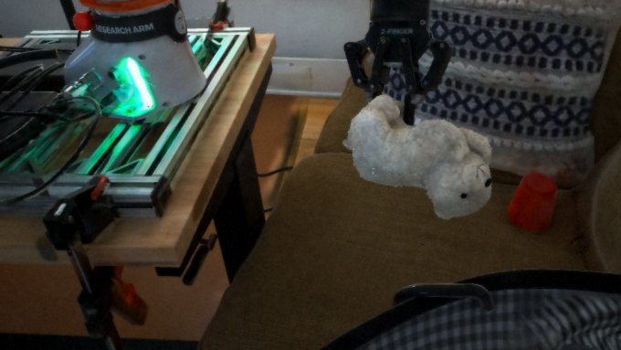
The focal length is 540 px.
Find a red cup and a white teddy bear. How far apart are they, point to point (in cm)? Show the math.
Red cup: pixel (534, 211), depth: about 94.0 cm
White teddy bear: pixel (454, 183), depth: about 54.5 cm
Difference in the image plane: about 23.4 cm
Depth difference = 94.0 - 54.5 = 39.5 cm
Total distance = sqrt(difference in the image plane^2 + depth difference^2) = sqrt(23.4^2 + 39.5^2) = 45.9 cm
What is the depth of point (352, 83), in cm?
142.3
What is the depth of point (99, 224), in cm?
62.0
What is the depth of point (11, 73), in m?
0.92
